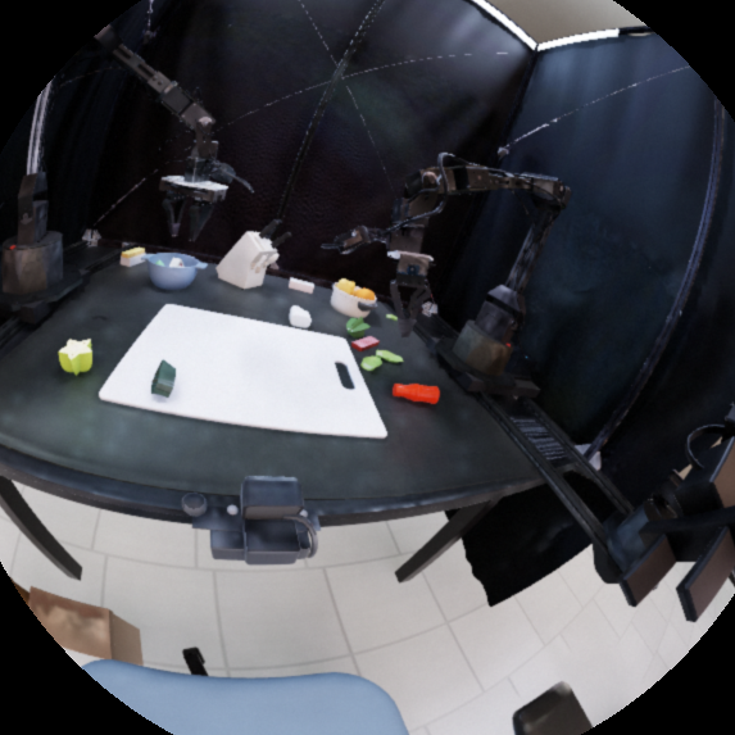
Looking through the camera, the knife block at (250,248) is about twenty-three inches away.
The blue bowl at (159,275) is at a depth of eighteen inches.
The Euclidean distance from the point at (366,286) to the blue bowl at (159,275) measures twenty-five inches.
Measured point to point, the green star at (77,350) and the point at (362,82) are thirty-six inches apart.
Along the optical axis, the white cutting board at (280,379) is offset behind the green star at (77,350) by seven inches.
